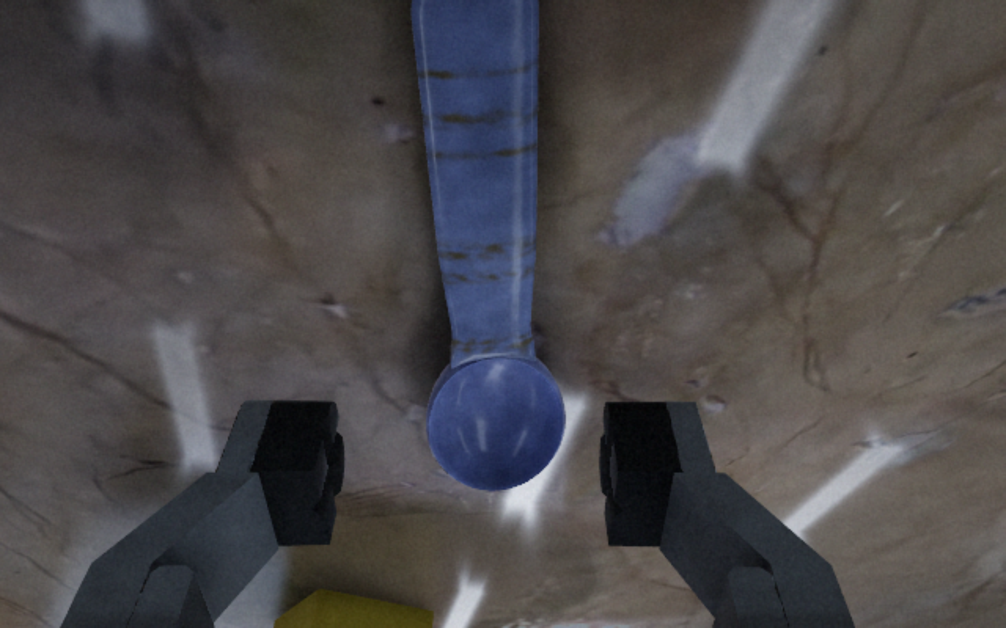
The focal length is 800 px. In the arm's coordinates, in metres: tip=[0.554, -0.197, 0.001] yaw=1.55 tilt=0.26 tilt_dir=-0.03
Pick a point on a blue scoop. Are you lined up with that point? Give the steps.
Blue scoop: pixel (489, 270)
Spot straight below the gripper: (476, 276)
Offset right in the image ≈ 0.002 m
Offset up in the image ≈ 0.002 m
Image right, in the arm's axes = (cos(yaw), sin(yaw)) = (cos(1.55), sin(1.55)) = (0.021, 1.000)
Image up, in the arm's axes = (-sin(yaw), cos(yaw)) = (-1.000, 0.021)
Move = offset right × image right + offset up × image up = 0.002 × (0.021, 1.000) + 0.002 × (-1.000, 0.021) = (-0.002, 0.002) m
Goal = tip + move = (0.554, -0.197) + (-0.002, 0.002) = (0.552, -0.195) m
Distance to move = √((-0.002)² + 0.002²) = 0.003 m
Lined up (within 0.02 m)? 0.003 < 0.02, so yes
